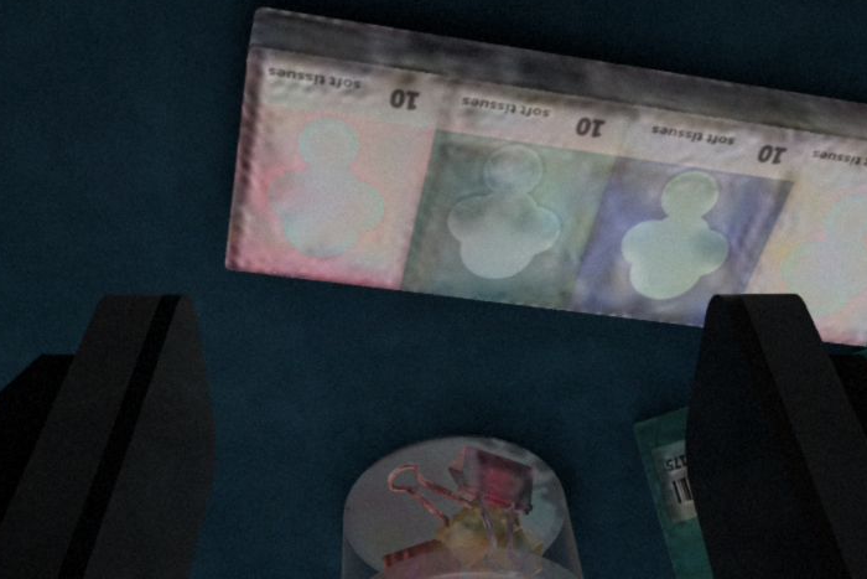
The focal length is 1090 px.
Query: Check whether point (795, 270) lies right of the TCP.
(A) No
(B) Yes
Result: B
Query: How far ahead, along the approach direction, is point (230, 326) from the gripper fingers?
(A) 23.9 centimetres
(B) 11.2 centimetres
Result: A
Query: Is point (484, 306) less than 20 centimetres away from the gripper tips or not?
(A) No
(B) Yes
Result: A
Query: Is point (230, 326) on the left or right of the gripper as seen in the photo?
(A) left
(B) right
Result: A
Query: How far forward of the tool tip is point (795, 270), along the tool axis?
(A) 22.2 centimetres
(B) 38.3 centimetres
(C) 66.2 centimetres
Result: A
